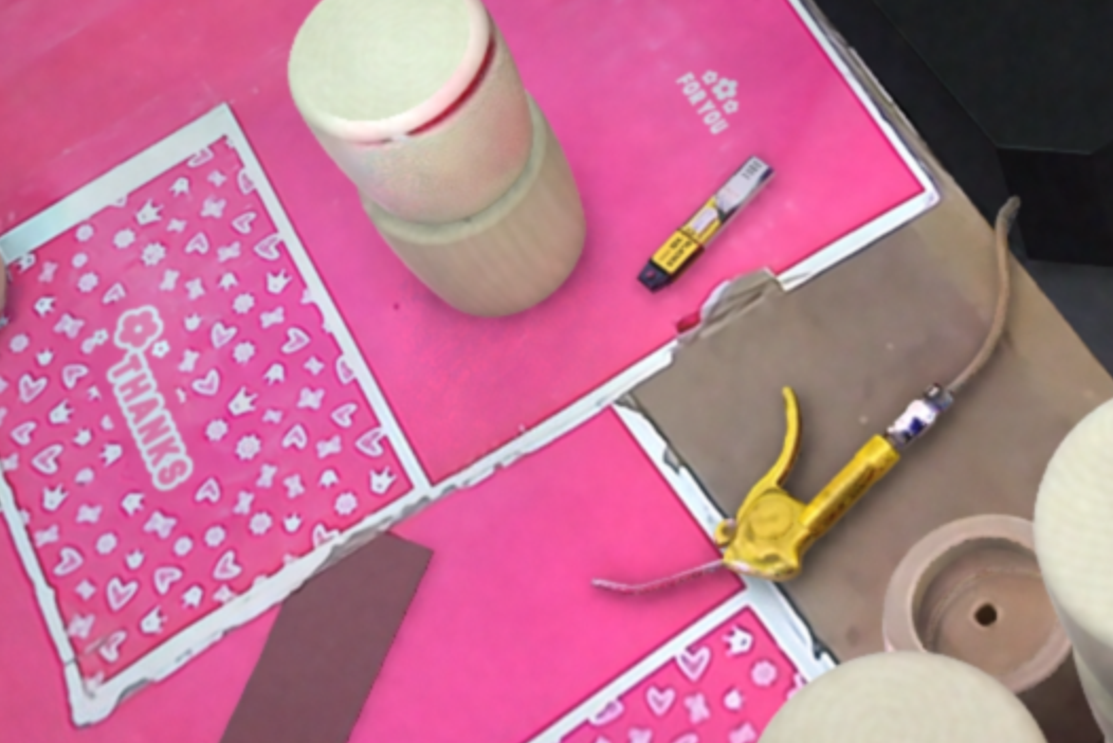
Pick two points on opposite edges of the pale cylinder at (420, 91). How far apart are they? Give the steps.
Actual span ~ 13.8 cm
Edge pixels: (328, 154), (503, 37)
Span in pixels = sqrt((503 - 328)**2 + (154 - 37)**2) = 211 px
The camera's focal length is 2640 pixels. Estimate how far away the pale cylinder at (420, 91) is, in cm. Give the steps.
Depth = focal length * actual span / span in pixels = 2640 * 13.8 / 211 = 172.7 cm
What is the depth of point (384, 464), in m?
1.882
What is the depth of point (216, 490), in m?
1.905
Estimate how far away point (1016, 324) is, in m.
1.816
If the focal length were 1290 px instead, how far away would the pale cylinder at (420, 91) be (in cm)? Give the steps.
Depth = focal length * actual span / span in pixels = 1290 * 13.8 / 211 = 84.4 cm
